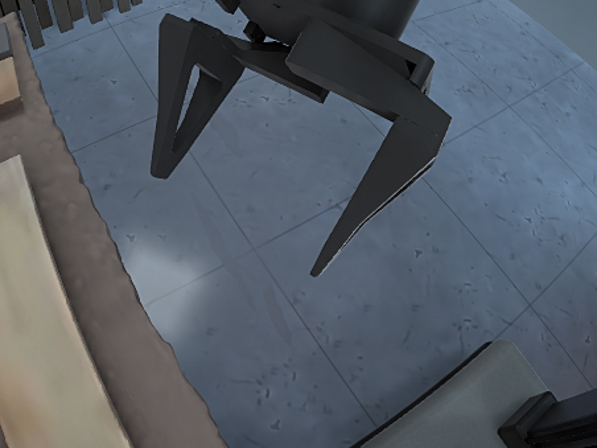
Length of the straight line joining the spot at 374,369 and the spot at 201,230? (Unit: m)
0.61

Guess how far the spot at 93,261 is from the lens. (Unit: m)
0.33

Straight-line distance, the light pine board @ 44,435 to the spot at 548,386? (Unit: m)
1.32

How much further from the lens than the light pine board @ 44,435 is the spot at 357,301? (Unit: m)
1.01

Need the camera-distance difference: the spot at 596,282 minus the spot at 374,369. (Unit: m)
0.19

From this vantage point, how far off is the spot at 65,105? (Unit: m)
1.49

